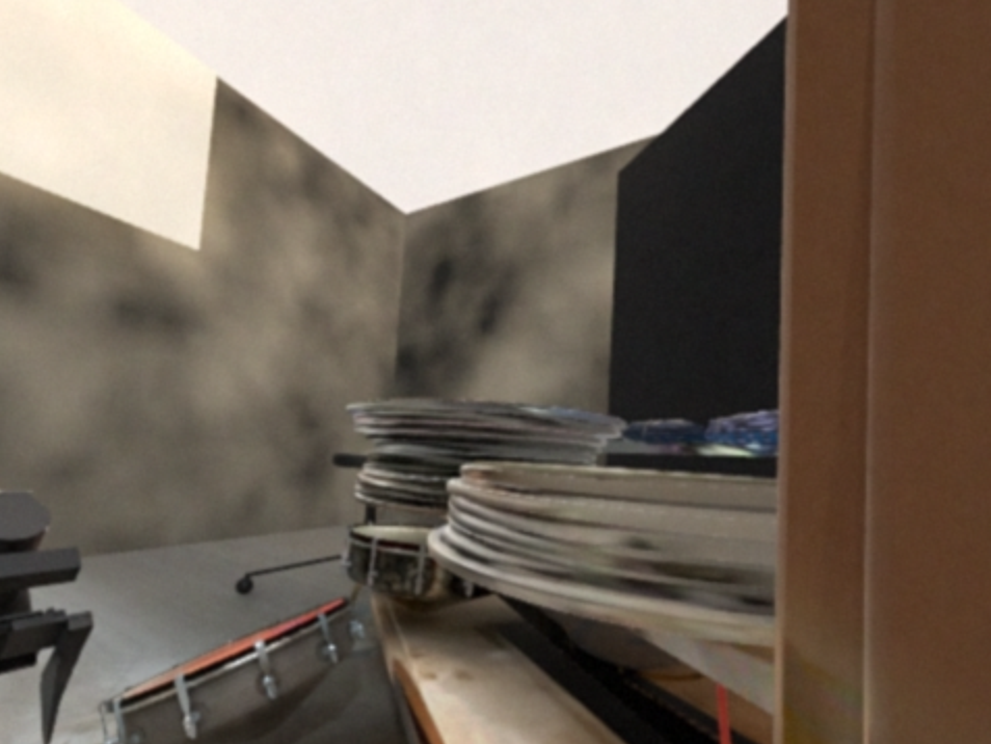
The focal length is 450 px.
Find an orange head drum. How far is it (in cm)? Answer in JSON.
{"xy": [285, 661], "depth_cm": 70.4}
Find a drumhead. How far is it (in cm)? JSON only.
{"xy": [636, 479], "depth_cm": 25.8}
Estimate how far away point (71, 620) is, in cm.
45.8
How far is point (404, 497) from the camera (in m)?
0.62
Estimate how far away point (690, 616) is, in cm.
22.8
